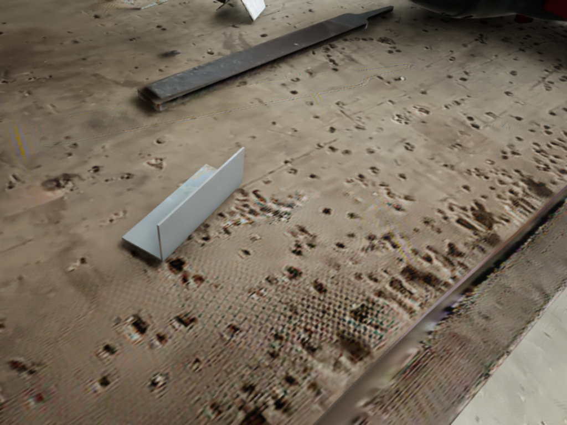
Q1. How far into the scene is the grey metal file at x=250, y=62, counting from the camera in meters?
A1. 0.246 metres

Q2. What is the true 3D distance from the small silver metal bracket at x=189, y=200 to point x=422, y=0 in meters?
A2. 0.237 metres

Q3. What's the distance from my viewpoint to the small silver metal bracket at x=189, y=200 in meters?
A3. 0.153 metres

Q4. How far is point x=149, y=231 from where the picture was taken in meters?
A4. 0.162 metres

Q5. how far away is point x=196, y=228 from the camera in this shot
Measure in meters.
A5. 0.166 metres

